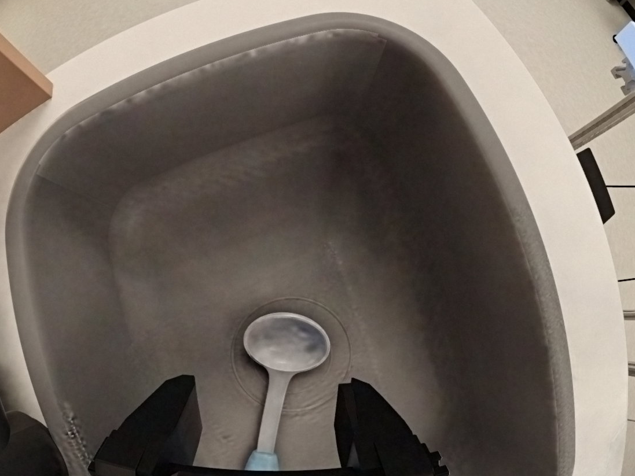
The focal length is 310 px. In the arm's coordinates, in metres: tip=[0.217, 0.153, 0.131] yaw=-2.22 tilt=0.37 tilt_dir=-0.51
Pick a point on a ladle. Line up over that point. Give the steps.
Ladle: at (299, 347)
Going straight down, the gripper lands at: (273, 375)
Offset right in the picture ~ 0.013 m
Offset up in the picture ~ 0.013 m
Picture right, in the arm's axes = (cos(yaw), sin(yaw)) = (cos(-2.22), sin(-2.22)) = (-0.605, -0.797)
Picture up, in the arm's axes = (-sin(yaw), cos(yaw)) = (0.797, -0.605)
Move = offset right * picture right + offset up * picture up = 0.013 * (-0.605, -0.797) + 0.013 * (0.797, -0.605) = (0.002, -0.018) m
New position = tip + move = (0.217, 0.153) + (0.002, -0.018) = (0.219, 0.135) m
Distance to move = sqrt(0.002**2 + (-0.018)**2) = 0.018 m
Already lined up (within 0.02 m)? 0.018 < 0.02, so yes
